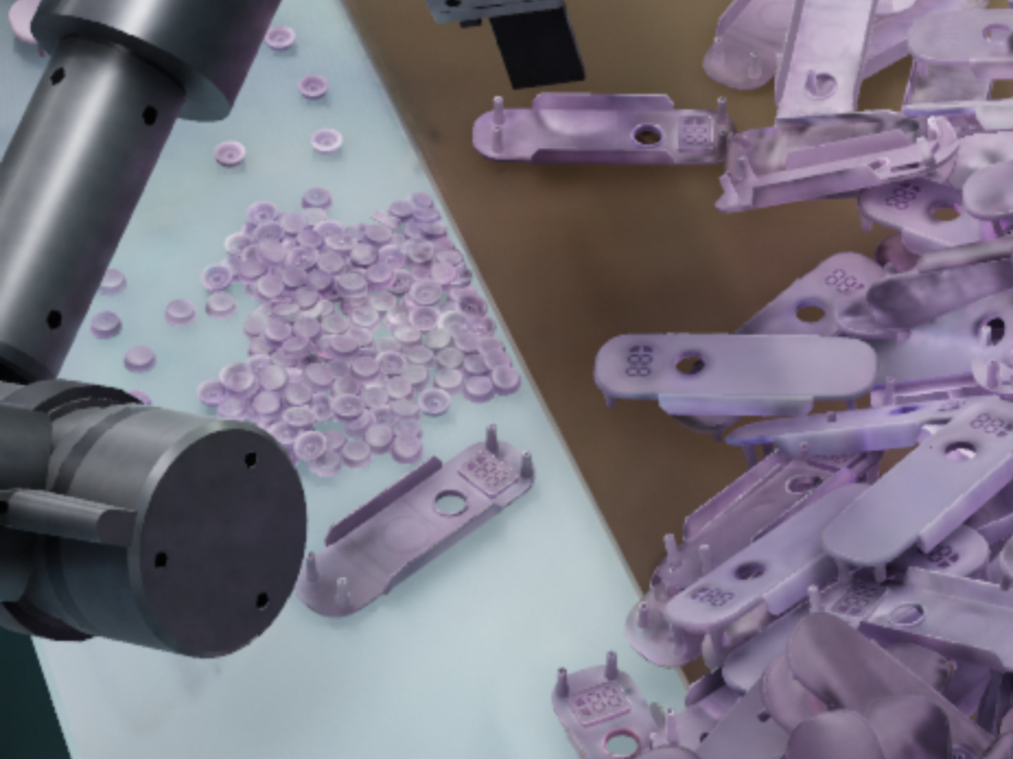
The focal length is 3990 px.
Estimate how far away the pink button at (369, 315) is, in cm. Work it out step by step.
Real span ≈ 10.9 cm
Edges: (196, 397), (470, 269)
Span in pixels = √((470 − 196)² + (397 − 269)²) = 302 px
Depth = focal length × real span ÷ span in pixels = 3990 × 10.9 ÷ 302 = 144.0 cm
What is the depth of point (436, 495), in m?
1.341
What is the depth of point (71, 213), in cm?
106.7
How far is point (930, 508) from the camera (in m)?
1.257
